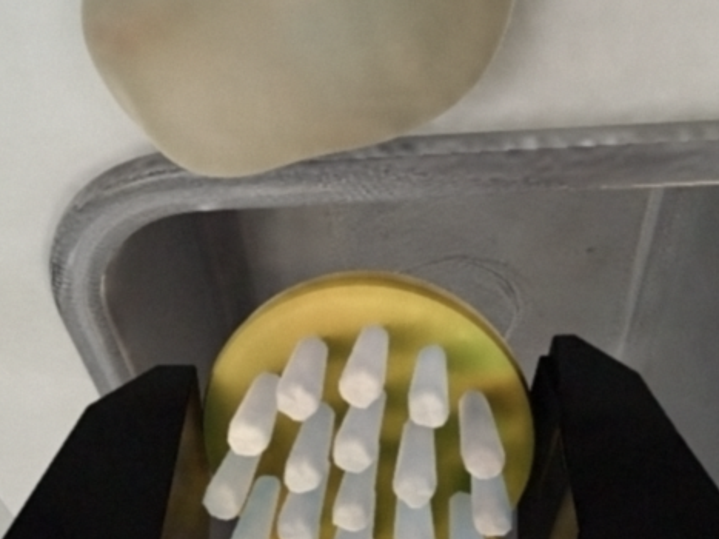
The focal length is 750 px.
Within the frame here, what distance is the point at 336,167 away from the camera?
0.457 ft

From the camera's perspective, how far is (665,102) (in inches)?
5.35

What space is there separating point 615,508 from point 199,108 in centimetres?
6.5

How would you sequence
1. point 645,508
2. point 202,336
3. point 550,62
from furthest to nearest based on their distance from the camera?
point 202,336 > point 550,62 > point 645,508

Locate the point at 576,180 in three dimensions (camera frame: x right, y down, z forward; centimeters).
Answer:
(4.1, -1.7, 14.1)

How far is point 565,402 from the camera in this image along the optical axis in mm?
79

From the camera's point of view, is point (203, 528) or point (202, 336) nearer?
point (203, 528)

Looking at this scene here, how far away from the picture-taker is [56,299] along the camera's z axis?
0.537 feet

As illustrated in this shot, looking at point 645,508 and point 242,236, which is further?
point 242,236

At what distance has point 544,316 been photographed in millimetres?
273

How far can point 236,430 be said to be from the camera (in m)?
0.07

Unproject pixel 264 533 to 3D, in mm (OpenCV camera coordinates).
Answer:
(-10, 28, 80)

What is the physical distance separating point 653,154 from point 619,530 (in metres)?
0.09

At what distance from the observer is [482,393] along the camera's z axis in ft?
0.28

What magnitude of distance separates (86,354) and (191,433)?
10.1 cm

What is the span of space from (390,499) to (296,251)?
0.17 meters

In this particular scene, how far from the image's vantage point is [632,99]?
0.444ft
